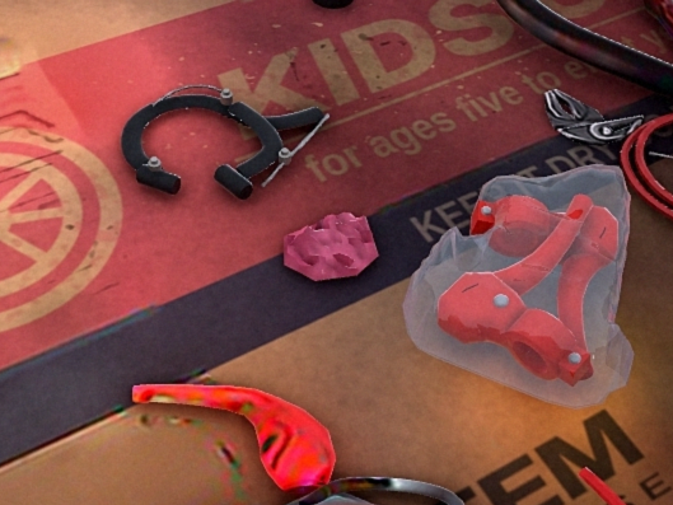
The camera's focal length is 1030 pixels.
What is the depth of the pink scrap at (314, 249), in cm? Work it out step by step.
True span ≈ 5.6 cm
Edge pixels: (283, 255), (373, 239)
Span in the image = √((373 - 283)² + (255 - 239)²) = 91 px
Distance = focal length · true span / span in the image = 1030 · 5.6 / 91 = 63.4 cm
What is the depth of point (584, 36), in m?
0.717
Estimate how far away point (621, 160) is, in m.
0.683
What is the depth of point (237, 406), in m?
0.537
